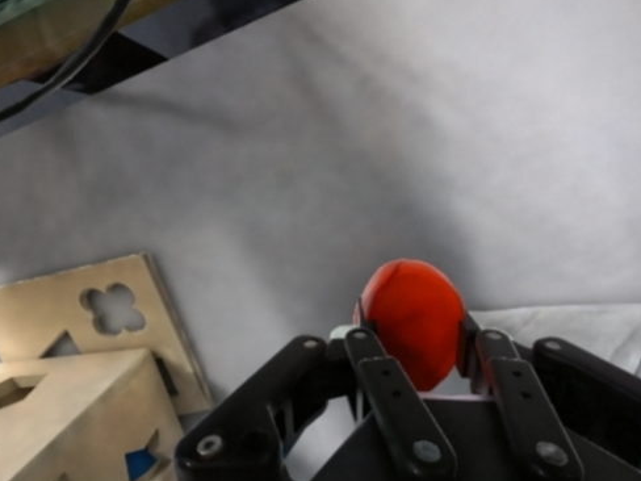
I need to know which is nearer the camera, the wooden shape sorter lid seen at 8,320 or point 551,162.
point 551,162

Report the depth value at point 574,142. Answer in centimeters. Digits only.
18.7

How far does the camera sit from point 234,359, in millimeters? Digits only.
244

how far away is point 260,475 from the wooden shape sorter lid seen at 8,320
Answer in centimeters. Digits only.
27.1

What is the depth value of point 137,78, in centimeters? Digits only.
20.7

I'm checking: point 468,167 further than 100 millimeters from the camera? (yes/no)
yes

